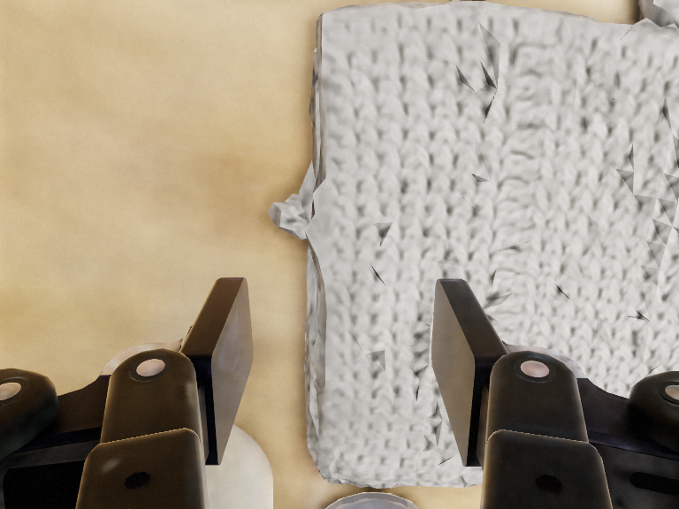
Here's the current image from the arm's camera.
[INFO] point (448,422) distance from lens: 17.8 cm
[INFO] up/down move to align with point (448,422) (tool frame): 5.2 cm down
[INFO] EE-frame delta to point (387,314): 1.3 cm to the right / 1.5 cm down / 2.9 cm forward
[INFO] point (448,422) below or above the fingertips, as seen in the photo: below
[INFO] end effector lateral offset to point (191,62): 3.8 cm to the left
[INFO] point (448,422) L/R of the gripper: right
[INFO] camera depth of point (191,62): 14.6 cm
